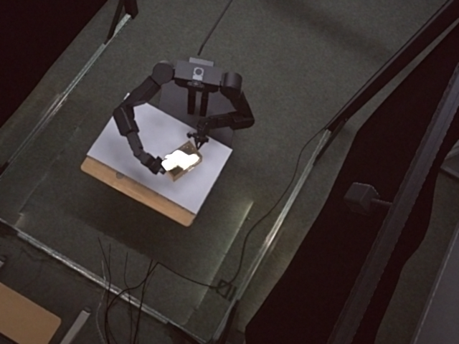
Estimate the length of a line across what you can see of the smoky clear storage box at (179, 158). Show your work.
Real size ≈ 16.4 cm
Edges: (174, 150), (189, 171)
Size in pixels = √((189 - 174)² + (171 - 150)²) = 26 px
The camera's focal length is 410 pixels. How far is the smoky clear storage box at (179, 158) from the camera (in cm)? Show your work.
Depth = focal length · real size / size in pixels = 410 · 16.4 / 26 = 258.6 cm
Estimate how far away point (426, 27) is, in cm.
202.0
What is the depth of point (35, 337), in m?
2.193
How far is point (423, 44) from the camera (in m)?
2.117
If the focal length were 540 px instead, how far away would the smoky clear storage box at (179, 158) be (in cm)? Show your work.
Depth = focal length · real size / size in pixels = 540 · 16.4 / 26 = 340.6 cm
